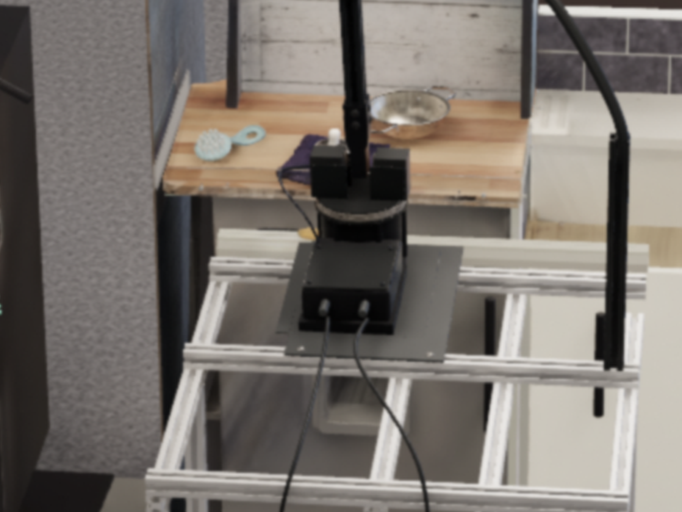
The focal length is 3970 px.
Depth estimate for the silver metal pan at pixel (404, 105), please.
(A) 2.08 m
(B) 6.67 m
(C) 3.07 m
(D) 4.53 m

(D)

I want to know how far point (341, 248) is from the silver metal pan at pixel (404, 105).
(A) 0.45 m
(B) 0.23 m

(A)

Given 3 m, is point (480, 490) nearer the camera than that?
(A) No
(B) Yes

(A)

Measure the straight-line distance from point (551, 354) to the pale teal brush at pixel (221, 141).
(A) 2.08 m
(B) 0.75 m
(C) 1.25 m
(D) 0.45 m

(D)

The pale teal brush at pixel (221, 141): more than 7 m from the lens or not?
(A) Yes
(B) No

(B)

